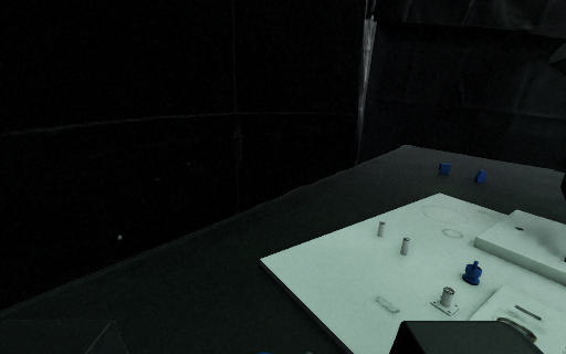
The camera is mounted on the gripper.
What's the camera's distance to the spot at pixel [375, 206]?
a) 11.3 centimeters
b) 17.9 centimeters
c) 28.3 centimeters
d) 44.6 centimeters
d
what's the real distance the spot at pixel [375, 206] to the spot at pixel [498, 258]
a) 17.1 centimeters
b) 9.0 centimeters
a
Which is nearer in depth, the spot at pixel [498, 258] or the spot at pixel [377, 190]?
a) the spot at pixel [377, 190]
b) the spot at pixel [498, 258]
b
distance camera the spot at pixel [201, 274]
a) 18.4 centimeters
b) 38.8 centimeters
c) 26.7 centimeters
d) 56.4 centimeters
c
